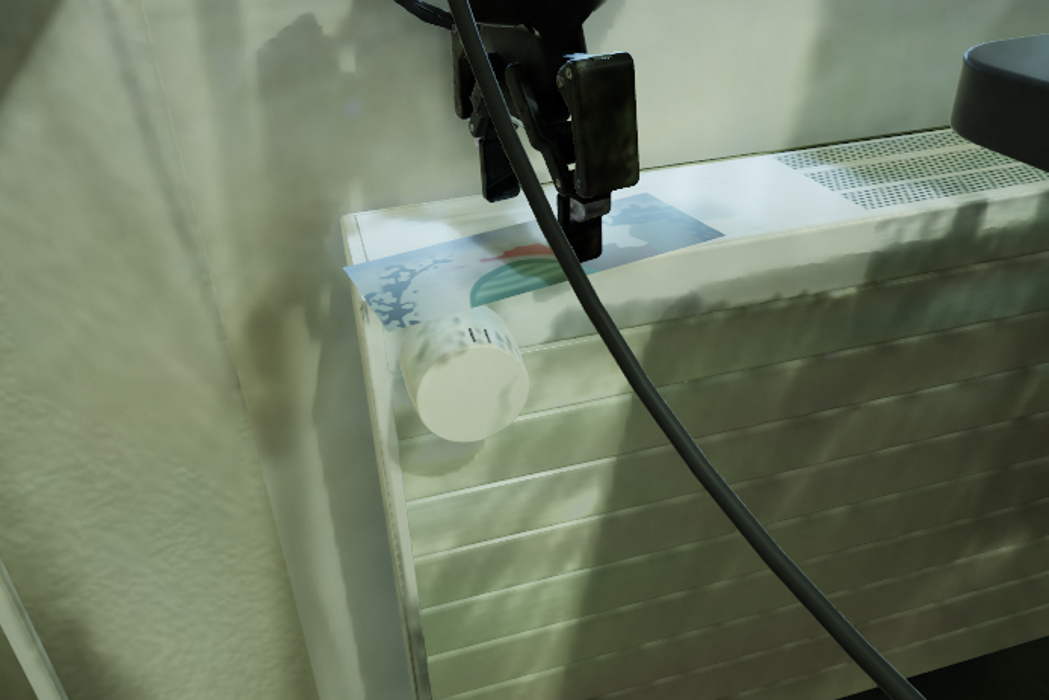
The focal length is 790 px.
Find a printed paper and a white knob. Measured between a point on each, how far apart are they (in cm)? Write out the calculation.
Printed paper: at (522, 248), depth: about 44.0 cm
White knob: at (449, 386), depth: about 37.7 cm
Difference across the image: about 7.7 cm
Depth difference = 44.0 - 37.7 = 6.3 cm
Distance = sqrt(difference across the image^2 + depth difference^2) = sqrt(7.7^2 + 6.3^2) = 9.9 cm
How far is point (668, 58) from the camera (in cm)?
51.7
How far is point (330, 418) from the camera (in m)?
0.58
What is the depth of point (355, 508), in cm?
62.1
